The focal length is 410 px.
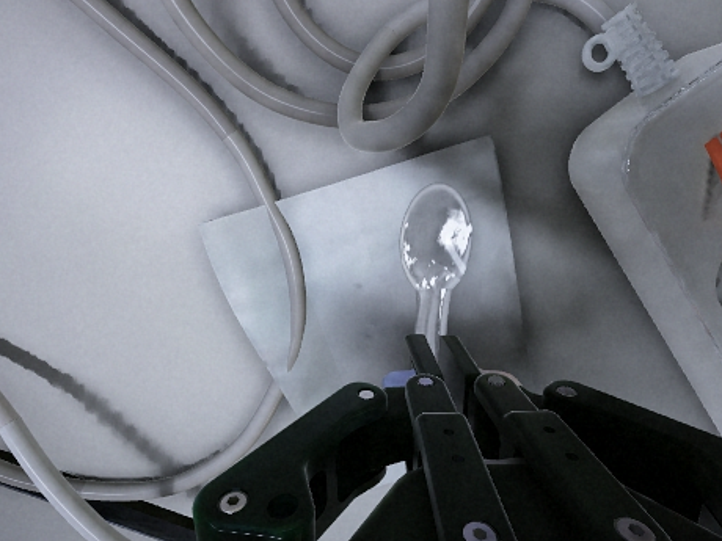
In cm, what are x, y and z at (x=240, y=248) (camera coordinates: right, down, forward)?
(-4.8, -0.9, 16.5)

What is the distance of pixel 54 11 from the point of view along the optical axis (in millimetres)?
153

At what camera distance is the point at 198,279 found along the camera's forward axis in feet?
0.589

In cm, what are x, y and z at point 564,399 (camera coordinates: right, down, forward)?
(5.6, 3.6, 11.5)

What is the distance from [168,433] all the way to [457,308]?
151 mm

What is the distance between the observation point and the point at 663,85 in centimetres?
15.0

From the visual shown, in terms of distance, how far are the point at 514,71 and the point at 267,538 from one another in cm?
17.6

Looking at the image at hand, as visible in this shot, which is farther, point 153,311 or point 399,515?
point 153,311

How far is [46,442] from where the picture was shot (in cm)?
19.4

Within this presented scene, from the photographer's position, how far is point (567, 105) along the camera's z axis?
172mm

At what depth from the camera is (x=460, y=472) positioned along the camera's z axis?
0.080 m

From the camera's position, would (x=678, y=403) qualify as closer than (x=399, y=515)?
No

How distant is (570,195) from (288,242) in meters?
0.122

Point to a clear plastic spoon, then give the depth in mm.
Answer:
(443, 236), 157 mm

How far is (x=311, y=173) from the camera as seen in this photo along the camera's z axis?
17.2cm

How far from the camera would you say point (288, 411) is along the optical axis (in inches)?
7.78

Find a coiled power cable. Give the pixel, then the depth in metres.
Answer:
(454, 19), 0.085 metres

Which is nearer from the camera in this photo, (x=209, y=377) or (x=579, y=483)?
(x=579, y=483)

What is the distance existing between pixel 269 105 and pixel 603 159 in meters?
0.119
